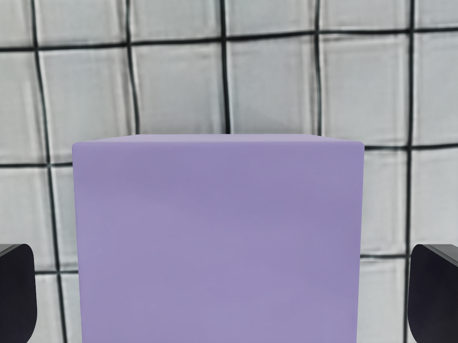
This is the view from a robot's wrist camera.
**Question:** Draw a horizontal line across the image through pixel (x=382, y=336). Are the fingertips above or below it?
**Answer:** above

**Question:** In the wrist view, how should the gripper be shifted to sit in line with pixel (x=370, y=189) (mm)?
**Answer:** right 61 mm, up 9 mm

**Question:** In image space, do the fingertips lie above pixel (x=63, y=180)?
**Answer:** no

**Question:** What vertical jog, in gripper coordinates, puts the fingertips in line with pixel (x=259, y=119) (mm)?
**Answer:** up 38 mm

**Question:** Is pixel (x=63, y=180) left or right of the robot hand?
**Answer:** left

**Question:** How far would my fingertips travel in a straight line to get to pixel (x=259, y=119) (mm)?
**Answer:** about 80 mm

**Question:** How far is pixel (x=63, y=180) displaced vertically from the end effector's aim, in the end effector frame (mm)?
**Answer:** up 13 mm

